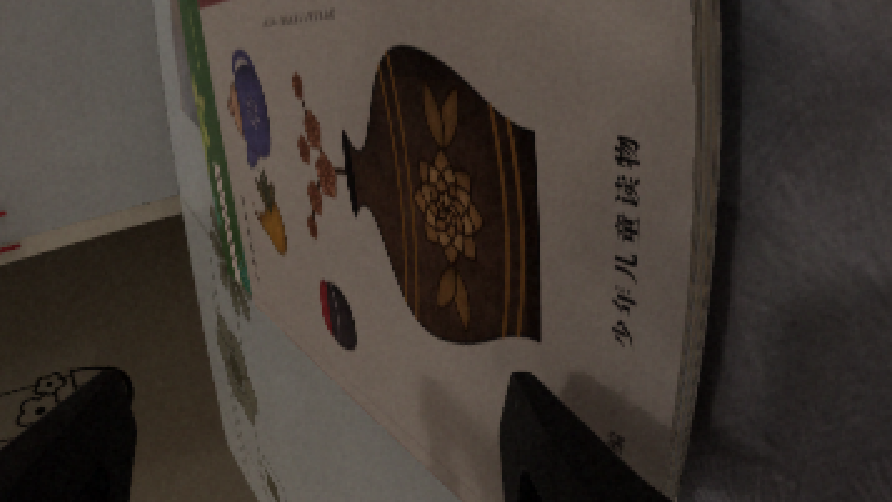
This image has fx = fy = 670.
How deep is the white book at (446, 173) relative to the fingertips, in the gripper's pointing direction?
(a) 0.148 metres
(b) 0.052 metres
(c) 0.088 metres
(d) 0.250 metres
(b)
If you want to line up with the white book at (446, 173), is it a left or a right move?
(a) left
(b) right
(b)
Along the gripper's forward direction, how far do the fingertips have left to the spot at (450, 358)?
(a) 0.045 metres
(b) 0.087 metres
(a)
The gripper must shift which way to line up with the spot at (698, 415), left or right?
(a) right
(b) left
(a)
How far left or right of the fingertips is the spot at (450, 358)?
(a) 0.029 metres right
(b) 0.029 metres left
(a)
What distance is the spot at (698, 415) from the camera at?
(a) 0.123 metres
(b) 0.219 metres
(a)
